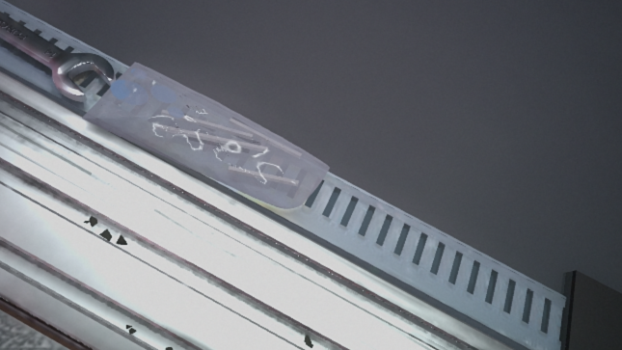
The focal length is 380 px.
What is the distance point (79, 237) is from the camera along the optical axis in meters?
0.180

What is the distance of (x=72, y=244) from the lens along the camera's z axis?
17.8 cm

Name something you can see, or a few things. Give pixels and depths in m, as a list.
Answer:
- silver wrench (53, 60): 0.203 m
- translucent plastic pack (259, 167): 0.201 m

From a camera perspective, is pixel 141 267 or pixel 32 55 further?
pixel 32 55

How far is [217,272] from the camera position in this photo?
0.188m

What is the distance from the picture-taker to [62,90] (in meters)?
0.196

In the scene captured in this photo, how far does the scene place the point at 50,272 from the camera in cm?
18.0

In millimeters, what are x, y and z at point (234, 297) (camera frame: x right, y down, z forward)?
(-38, 61, 193)

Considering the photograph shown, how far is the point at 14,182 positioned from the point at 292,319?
0.514 feet

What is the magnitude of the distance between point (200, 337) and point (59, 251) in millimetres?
77

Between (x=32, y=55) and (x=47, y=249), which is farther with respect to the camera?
(x=32, y=55)

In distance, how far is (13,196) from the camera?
7.12 inches

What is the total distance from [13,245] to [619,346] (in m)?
0.309

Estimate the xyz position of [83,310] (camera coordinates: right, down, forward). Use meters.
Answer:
(-0.101, 0.060, 0.170)

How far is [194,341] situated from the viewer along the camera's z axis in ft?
0.570

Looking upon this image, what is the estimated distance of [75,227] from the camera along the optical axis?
18.2 centimetres

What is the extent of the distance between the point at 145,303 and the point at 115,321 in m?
0.018
